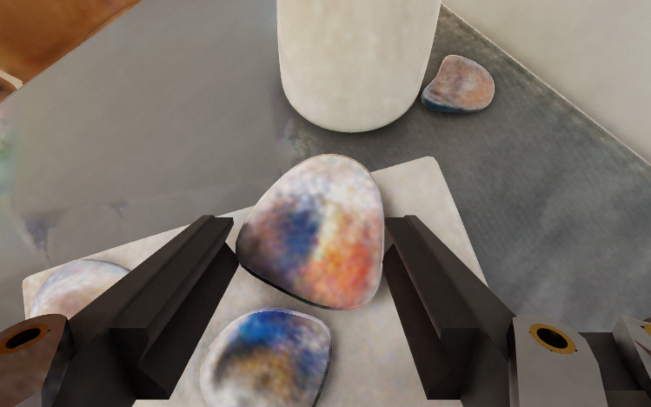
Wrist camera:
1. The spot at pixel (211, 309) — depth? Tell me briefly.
Close to 8.3 cm.
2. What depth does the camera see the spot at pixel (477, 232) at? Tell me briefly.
Roughly 21.3 cm from the viewpoint.
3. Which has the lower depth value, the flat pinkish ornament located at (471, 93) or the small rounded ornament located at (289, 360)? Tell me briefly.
The small rounded ornament, by the look of it.
